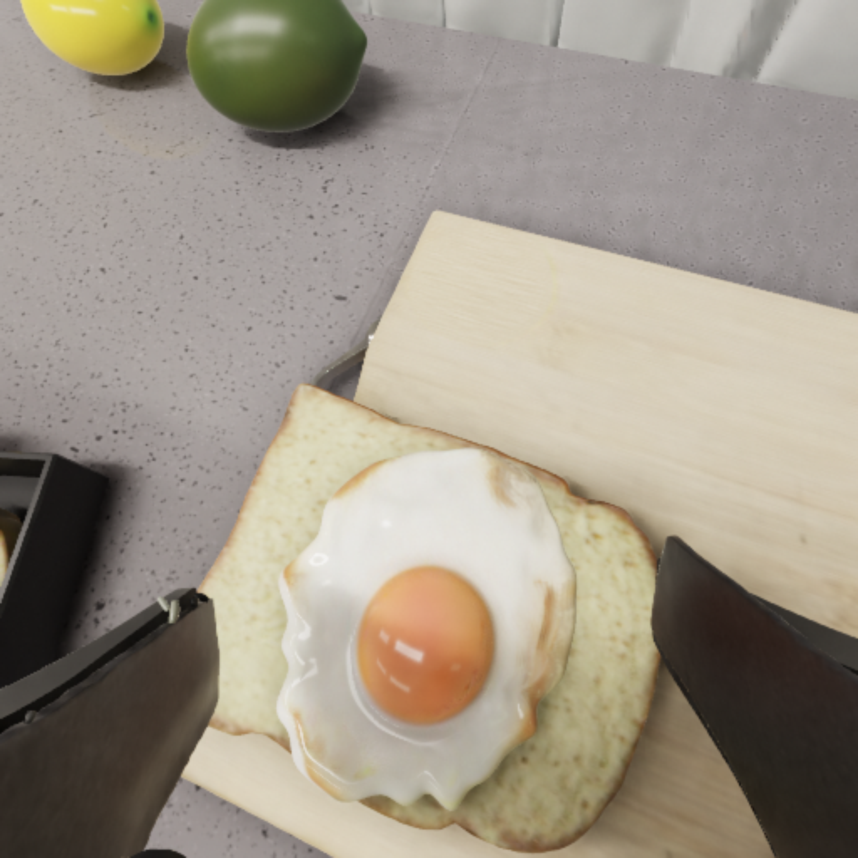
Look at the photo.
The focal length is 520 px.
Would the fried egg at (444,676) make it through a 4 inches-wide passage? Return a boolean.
True
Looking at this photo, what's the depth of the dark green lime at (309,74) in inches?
I'd estimate 9.4 inches.
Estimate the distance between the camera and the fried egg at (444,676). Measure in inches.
The depth is 5.3 inches.
